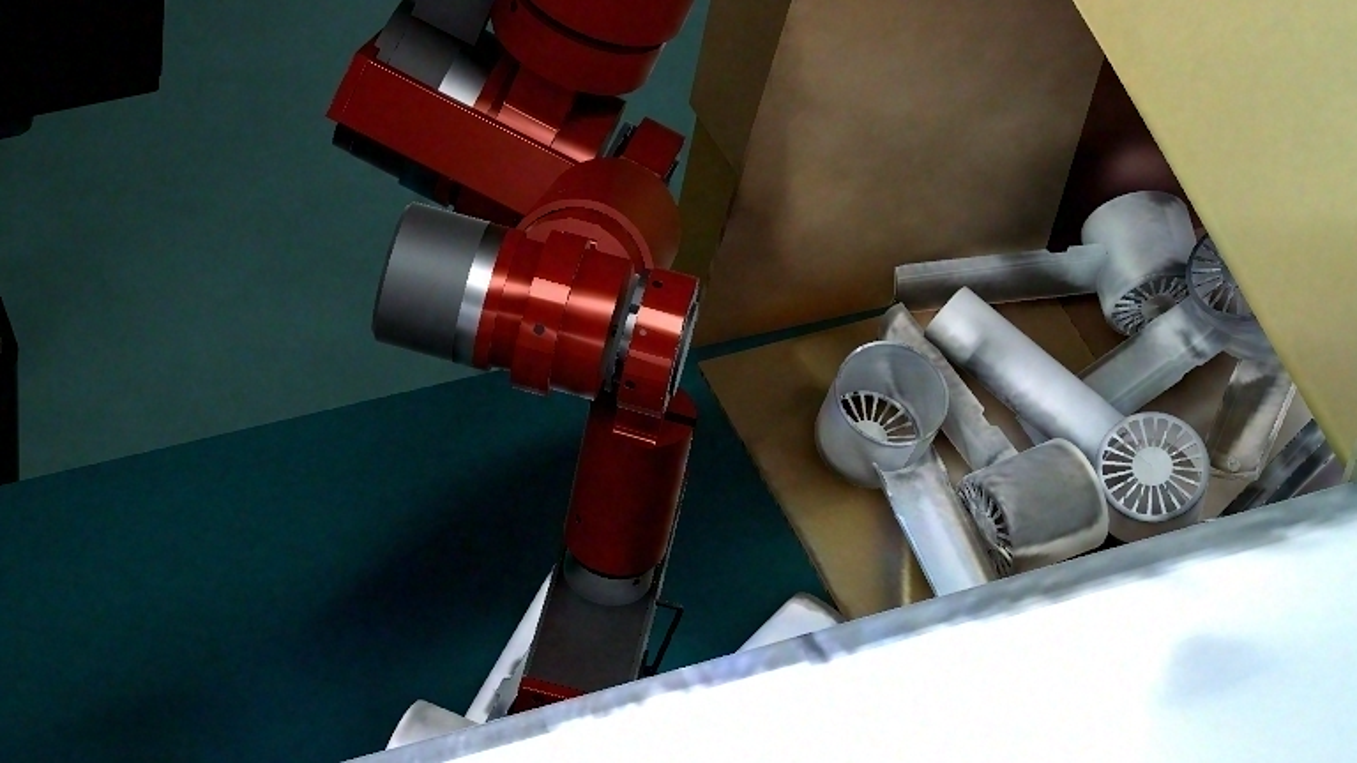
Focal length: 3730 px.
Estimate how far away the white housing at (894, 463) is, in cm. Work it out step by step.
True span ≈ 12.0 cm
Edges: (862, 346), (926, 578)
Apparent span = √((926 − 862)² + (578 − 346)²) = 241 px
Distance = focal length × true span / apparent span = 3730 × 12.0 / 241 = 185.7 cm
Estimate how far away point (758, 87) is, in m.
2.451
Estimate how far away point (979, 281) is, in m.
1.902
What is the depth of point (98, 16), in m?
1.569
